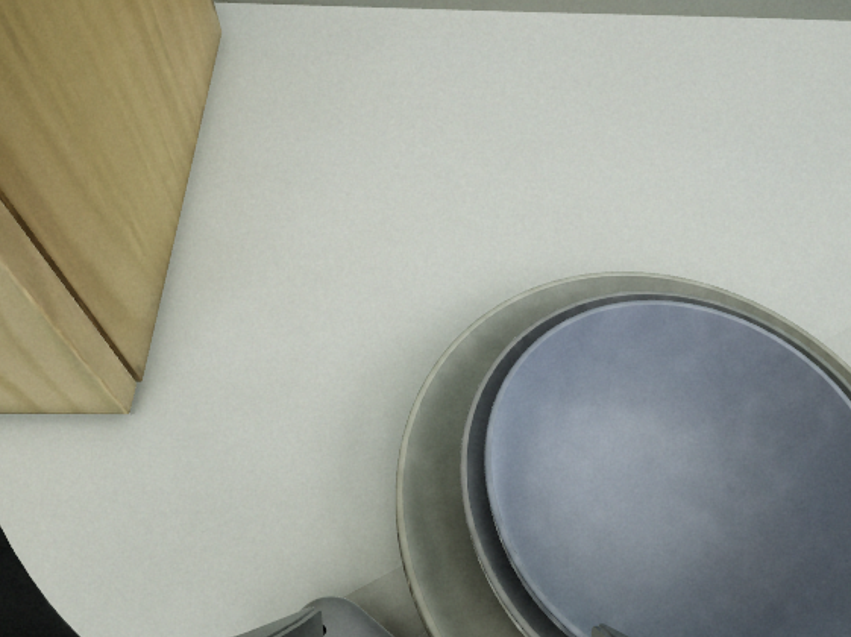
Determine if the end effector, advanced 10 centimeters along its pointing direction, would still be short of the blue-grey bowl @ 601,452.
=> yep
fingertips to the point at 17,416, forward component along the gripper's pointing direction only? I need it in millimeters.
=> Around 187 millimeters to go.
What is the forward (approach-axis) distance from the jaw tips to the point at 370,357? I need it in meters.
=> Roughly 0.231 meters ahead of the tips.
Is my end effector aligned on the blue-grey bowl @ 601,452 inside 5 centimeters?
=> nope
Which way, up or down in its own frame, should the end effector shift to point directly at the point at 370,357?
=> You'd move down.
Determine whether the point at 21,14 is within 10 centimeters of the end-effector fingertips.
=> nope
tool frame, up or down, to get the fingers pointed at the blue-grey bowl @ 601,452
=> It's down in the gripper's frame.
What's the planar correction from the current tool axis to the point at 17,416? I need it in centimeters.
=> Move 22.7 centimeters to the left and 9.0 centimeters down.
